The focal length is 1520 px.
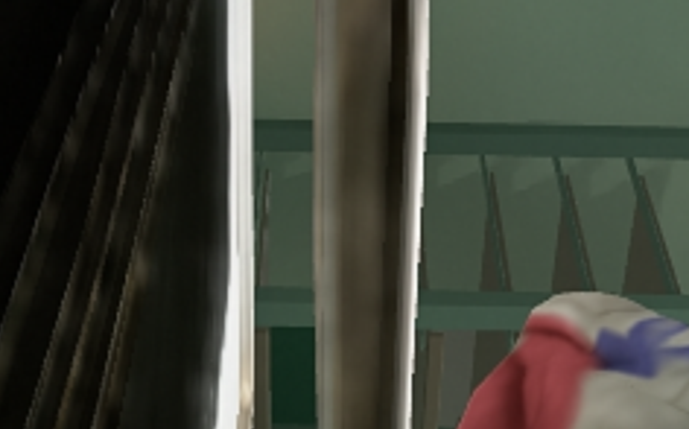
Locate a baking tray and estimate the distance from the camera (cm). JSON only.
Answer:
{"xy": [176, 354], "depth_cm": 42.1}

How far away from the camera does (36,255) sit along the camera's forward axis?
32.0 centimetres

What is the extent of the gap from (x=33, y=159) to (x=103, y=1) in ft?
0.504

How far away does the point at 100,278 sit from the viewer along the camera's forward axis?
30.7 cm

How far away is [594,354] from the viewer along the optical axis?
548 mm

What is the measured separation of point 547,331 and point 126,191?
0.864 feet

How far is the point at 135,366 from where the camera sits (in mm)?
333

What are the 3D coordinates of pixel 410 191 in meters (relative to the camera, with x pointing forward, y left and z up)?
(0.137, -0.006, 0.002)

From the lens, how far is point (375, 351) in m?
0.157

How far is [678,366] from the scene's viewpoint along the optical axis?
0.539 metres

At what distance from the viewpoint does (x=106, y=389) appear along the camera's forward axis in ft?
0.863

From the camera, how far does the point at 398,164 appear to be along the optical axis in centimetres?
13.6

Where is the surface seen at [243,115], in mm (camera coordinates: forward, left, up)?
(710, 47, 46)
